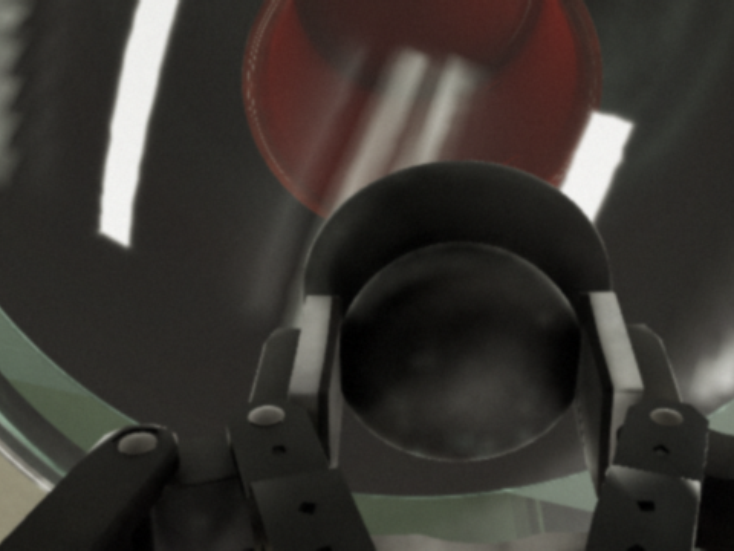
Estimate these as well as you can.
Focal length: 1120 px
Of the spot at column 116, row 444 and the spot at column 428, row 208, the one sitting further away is the spot at column 428, row 208.
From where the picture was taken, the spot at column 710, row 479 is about 16.0 cm away.
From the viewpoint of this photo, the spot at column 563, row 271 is 20.8 cm away.
